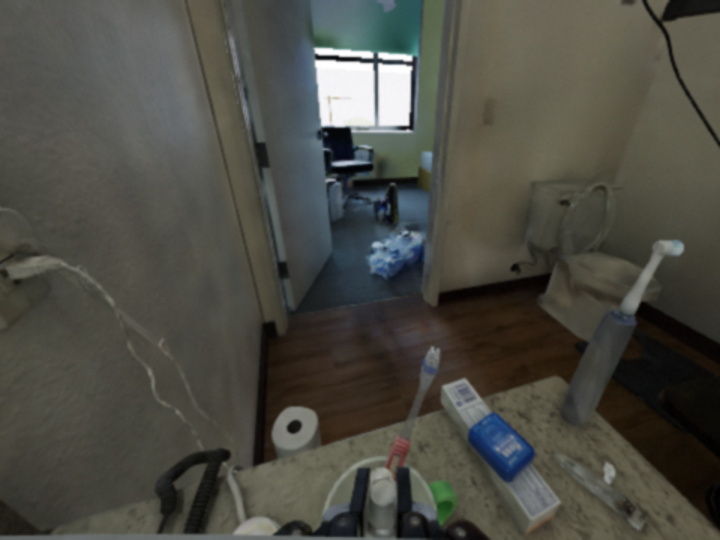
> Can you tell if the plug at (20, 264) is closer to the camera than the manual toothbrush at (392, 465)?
No
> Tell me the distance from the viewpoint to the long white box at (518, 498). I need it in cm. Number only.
24
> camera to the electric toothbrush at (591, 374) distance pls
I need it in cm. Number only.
28
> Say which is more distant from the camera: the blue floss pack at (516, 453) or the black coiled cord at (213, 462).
black coiled cord
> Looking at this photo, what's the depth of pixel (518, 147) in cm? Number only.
153
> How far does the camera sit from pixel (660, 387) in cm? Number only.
125
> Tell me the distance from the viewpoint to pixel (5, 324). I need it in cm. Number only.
29
